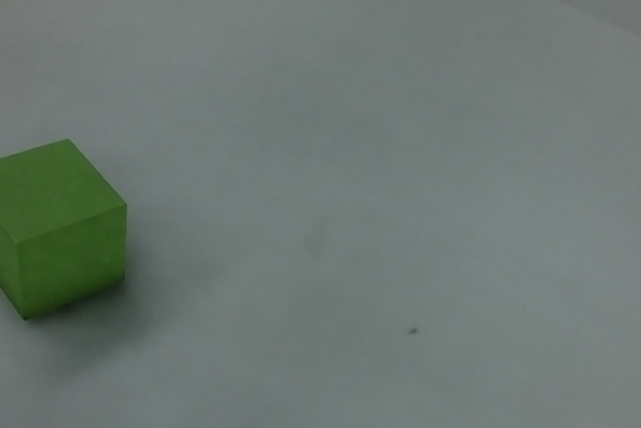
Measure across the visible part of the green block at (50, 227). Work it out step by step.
Actual span ≈ 4.6 cm
Opposite edges: (19, 152), (79, 298)
Apparent span = sqrt((79 - 19)^2 + (298 - 152)^2) = 158 px
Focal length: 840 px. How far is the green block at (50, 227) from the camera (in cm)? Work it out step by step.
Distance from the camera = focal length * actual span / apparent span = 840 * 4.6 / 158 = 24.5 cm
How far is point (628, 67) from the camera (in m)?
0.417
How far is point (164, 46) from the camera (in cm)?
36.0
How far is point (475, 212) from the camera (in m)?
0.319
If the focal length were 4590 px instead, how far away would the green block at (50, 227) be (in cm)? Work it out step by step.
Distance from the camera = focal length * actual span / apparent span = 4590 * 4.6 / 158 = 133.6 cm
